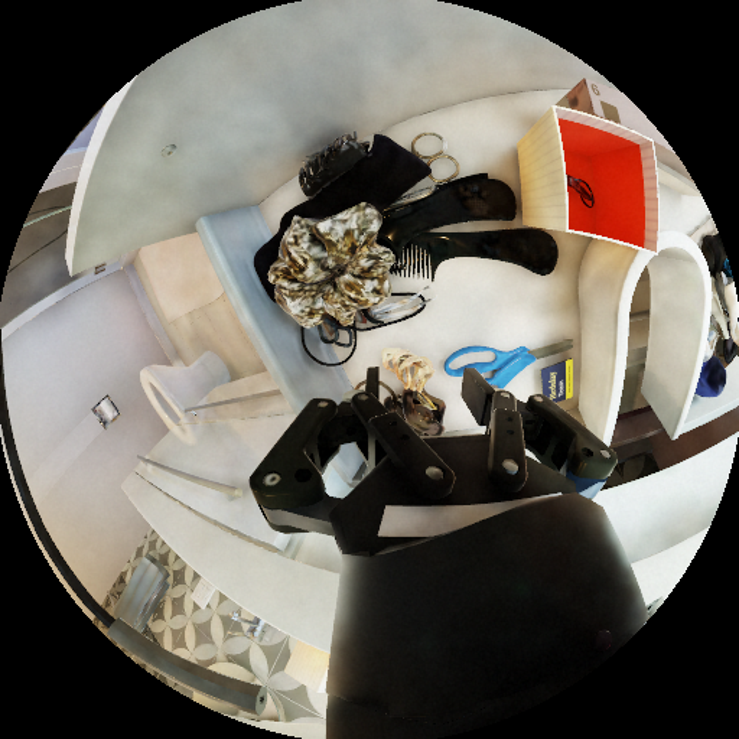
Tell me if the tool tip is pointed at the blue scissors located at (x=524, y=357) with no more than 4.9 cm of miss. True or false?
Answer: False.
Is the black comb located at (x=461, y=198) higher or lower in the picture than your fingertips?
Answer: Higher.
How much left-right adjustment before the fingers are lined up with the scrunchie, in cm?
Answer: 6.1 cm to the left.
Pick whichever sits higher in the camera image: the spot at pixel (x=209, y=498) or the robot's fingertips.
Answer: The robot's fingertips.
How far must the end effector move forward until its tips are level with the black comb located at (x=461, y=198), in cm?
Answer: Roughly 5.0 cm.
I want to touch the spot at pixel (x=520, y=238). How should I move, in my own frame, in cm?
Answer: 8.8 cm to the right / 10.2 cm up / 4.8 cm forward.
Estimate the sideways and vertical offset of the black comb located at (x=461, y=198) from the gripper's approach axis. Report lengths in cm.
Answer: 3.6 cm to the right / 12.8 cm up.
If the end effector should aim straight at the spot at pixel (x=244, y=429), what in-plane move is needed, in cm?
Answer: 29.2 cm to the left / 22.9 cm down.
